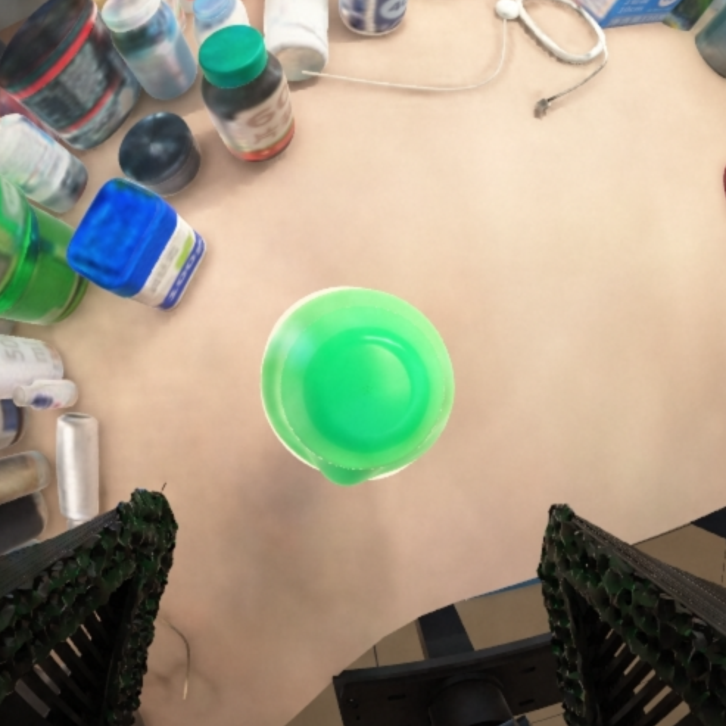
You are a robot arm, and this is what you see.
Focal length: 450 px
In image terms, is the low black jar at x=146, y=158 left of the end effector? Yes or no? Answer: Yes.
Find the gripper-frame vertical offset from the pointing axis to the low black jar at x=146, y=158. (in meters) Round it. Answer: 0.10 meters up.
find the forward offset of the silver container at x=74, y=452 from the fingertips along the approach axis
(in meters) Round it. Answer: 0.15 meters.
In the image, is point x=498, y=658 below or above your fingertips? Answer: Below.
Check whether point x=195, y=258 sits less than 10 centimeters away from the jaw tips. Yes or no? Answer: No.
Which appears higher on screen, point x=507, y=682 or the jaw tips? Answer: The jaw tips.
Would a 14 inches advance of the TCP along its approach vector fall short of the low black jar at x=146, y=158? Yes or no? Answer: No.
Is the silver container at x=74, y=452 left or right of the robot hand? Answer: Left.
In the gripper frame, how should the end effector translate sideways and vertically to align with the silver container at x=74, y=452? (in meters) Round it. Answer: 0.21 meters left, 0.09 meters down.
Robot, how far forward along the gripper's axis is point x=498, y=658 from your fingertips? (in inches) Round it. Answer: 4 inches.
